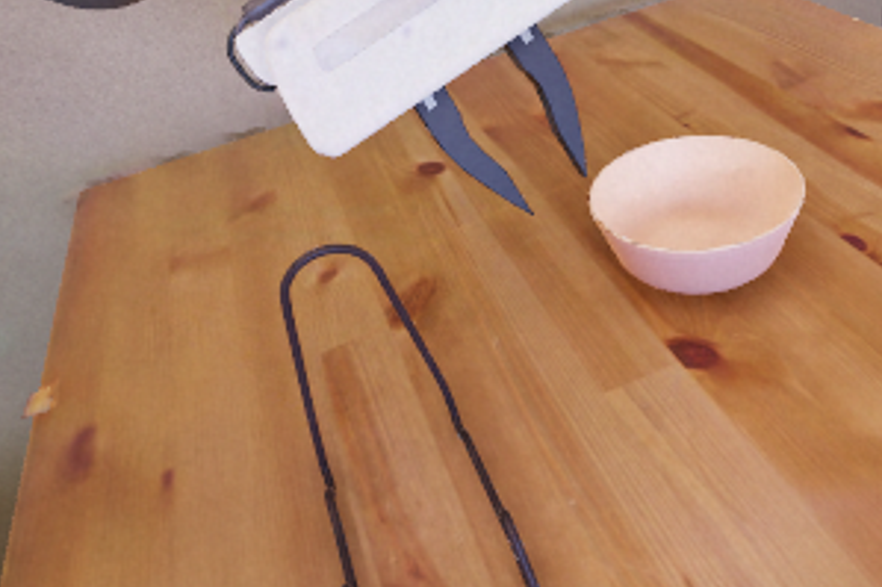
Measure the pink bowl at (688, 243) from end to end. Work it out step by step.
Actual size ≈ 12.1 cm
Endpoints: (593, 215), (795, 215)
Apparent size = 795 - 593 = 202 px
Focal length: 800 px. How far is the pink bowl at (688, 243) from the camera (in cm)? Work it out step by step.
Depth = focal length · actual size / apparent size = 800 · 12.1 / 202 = 47.9 cm
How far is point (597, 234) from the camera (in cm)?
55.7
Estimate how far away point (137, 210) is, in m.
0.720
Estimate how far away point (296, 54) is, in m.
0.423
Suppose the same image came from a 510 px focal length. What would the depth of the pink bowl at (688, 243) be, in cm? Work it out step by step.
Depth = focal length · actual size / apparent size = 510 · 12.1 / 202 = 30.5 cm
